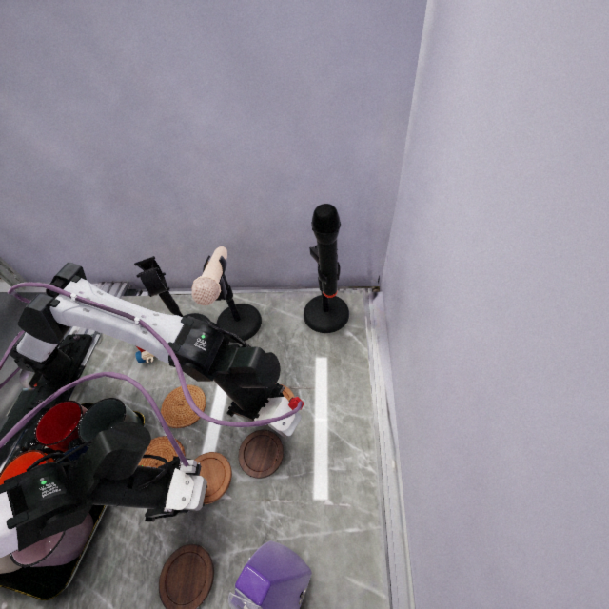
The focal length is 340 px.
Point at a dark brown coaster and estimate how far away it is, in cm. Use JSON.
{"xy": [181, 582], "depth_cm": 55.8}
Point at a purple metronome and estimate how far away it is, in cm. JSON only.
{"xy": [282, 589], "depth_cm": 43.1}
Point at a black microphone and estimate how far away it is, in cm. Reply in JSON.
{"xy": [328, 216], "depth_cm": 53.6}
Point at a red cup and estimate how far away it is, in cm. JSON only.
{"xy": [47, 430], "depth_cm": 68.3}
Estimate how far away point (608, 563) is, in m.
0.15
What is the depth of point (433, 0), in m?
0.46
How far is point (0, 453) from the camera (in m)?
0.72
